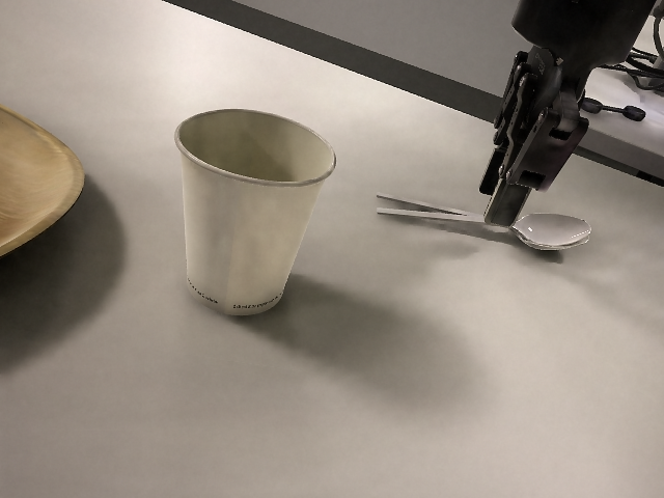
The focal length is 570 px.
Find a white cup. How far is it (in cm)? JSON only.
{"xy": [248, 160], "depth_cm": 32.3}
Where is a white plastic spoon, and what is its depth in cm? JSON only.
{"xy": [409, 202], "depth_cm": 44.8}
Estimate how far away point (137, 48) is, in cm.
60.6
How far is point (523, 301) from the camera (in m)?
0.380
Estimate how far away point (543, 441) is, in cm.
28.4
